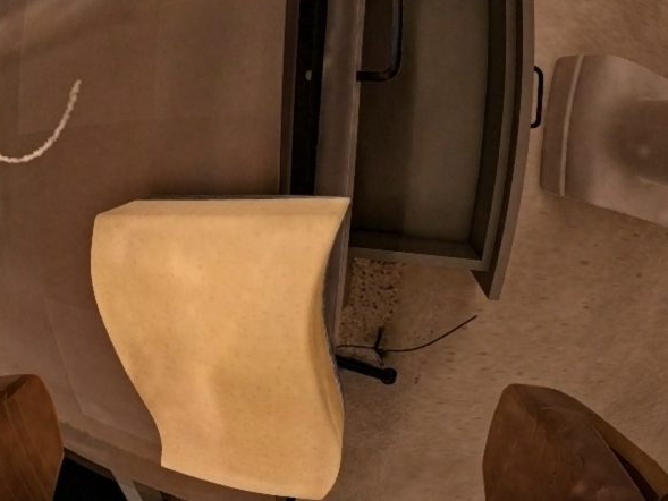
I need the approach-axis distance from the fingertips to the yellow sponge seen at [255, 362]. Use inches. 1.0 in
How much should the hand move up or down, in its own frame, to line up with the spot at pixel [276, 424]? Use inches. Down: 0.6 in
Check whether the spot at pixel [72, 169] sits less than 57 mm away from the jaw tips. No
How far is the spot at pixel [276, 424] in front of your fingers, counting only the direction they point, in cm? 2.9 cm
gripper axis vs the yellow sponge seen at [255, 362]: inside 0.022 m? Yes
